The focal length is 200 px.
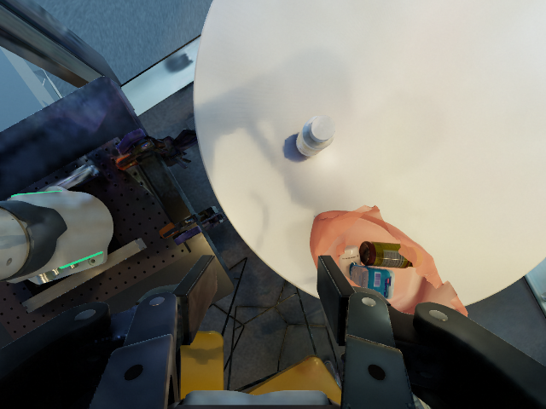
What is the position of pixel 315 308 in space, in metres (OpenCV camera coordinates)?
(0.327, 0.810, 1.549)

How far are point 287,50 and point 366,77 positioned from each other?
16.7cm

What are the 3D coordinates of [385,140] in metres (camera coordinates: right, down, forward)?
(0.234, -0.134, 0.416)

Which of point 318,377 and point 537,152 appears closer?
point 537,152

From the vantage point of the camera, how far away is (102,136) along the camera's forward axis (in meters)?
0.453

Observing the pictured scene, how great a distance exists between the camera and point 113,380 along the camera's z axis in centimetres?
3.8

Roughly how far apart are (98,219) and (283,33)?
0.520 meters

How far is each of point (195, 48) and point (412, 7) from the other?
1.445 m

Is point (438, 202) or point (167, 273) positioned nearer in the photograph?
point (438, 202)

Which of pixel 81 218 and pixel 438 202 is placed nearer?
pixel 81 218

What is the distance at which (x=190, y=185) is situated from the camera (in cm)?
145.7

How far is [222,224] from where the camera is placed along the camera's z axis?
4.866 ft

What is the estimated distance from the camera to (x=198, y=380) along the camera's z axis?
0.790 m

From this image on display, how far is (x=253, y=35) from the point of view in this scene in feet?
1.284

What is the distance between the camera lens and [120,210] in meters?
0.454

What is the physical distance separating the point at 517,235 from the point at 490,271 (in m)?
0.098

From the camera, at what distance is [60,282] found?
43.7 centimetres
